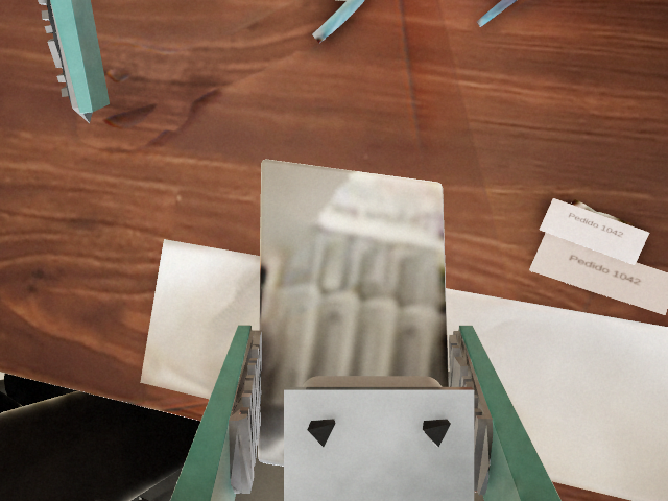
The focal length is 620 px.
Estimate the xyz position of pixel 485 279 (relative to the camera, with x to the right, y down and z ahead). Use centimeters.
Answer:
(9.2, 1.7, 37.8)

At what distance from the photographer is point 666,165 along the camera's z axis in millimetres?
356

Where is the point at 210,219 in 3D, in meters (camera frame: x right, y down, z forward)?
(-0.084, -0.021, 0.423)

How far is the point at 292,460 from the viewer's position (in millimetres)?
88

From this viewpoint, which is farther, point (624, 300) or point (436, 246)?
point (624, 300)

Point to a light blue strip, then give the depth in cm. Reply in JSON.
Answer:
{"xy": [487, 17], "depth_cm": 37.9}

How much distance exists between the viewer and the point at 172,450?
31.66 inches

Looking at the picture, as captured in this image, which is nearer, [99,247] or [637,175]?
[637,175]

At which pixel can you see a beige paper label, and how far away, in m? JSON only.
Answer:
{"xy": [601, 268], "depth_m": 0.360}

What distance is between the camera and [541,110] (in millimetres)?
374

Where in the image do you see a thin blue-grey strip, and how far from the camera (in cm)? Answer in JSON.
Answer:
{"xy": [334, 21], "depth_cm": 39.7}

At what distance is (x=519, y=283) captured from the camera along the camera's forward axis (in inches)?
14.68

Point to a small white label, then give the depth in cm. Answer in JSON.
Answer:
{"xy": [593, 237], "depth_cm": 36.0}

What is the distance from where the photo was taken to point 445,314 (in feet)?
0.618

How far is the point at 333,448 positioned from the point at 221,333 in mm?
337

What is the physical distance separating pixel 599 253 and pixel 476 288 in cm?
7.3

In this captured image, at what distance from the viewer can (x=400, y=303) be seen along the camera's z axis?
18.8cm

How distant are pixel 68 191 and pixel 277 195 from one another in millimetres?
311

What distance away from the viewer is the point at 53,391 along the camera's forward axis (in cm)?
98.9

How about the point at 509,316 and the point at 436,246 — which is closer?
the point at 436,246

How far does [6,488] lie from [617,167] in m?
0.561
